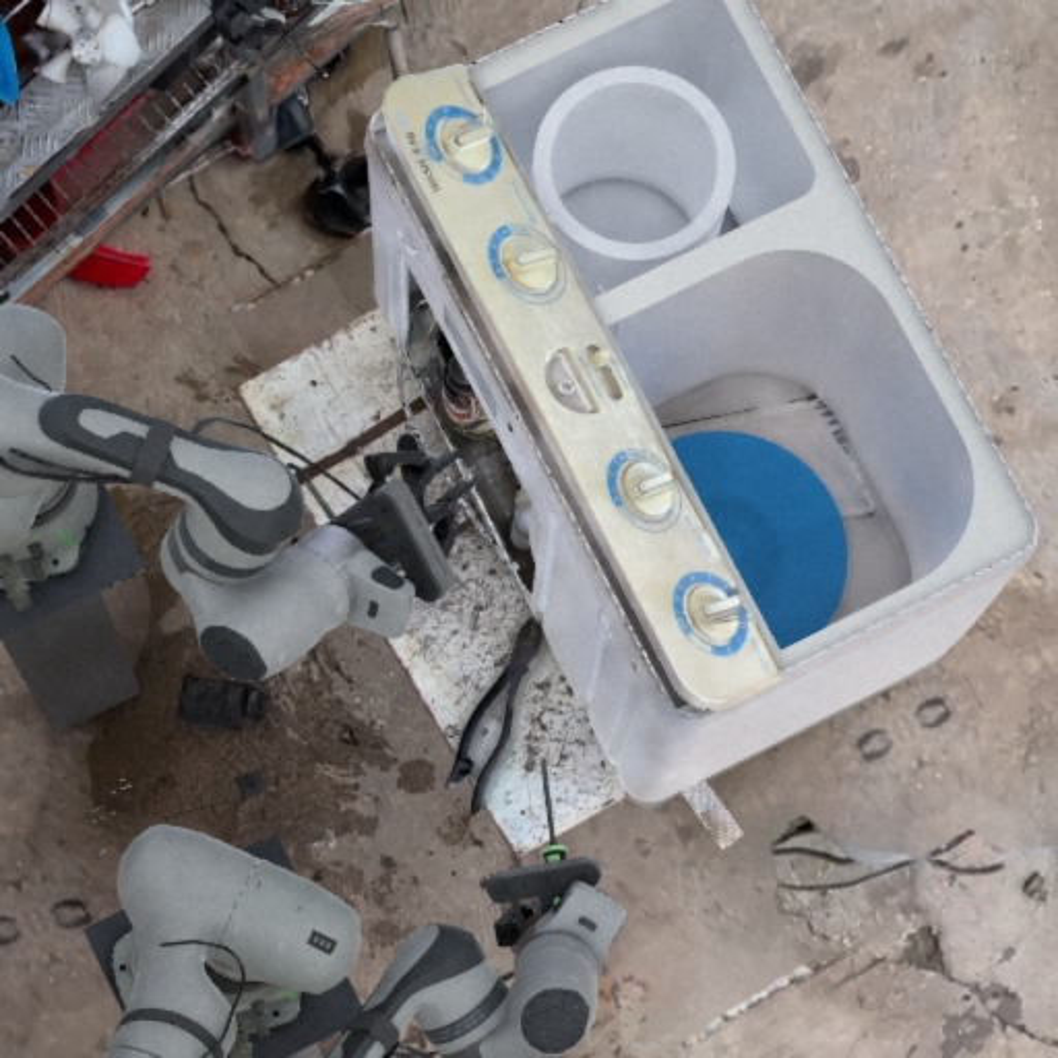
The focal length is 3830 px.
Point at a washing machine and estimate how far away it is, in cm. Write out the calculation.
Location: (668, 354)
Endpoints: (506, 46), (855, 702)
Span in pixels = sqrt((855 - 506)^2 + (702 - 46)^2) = 743 px
Physical span ≈ 77.6 cm
Depth = focal length * physical span / span in pixels = 3830 * 77.6 / 743 = 400.0 cm
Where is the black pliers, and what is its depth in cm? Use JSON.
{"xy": [527, 660], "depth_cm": 443.9}
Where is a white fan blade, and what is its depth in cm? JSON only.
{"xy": [102, 77], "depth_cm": 446.4}
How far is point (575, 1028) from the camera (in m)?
3.859
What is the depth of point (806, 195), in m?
3.802
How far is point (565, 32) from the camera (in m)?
3.830
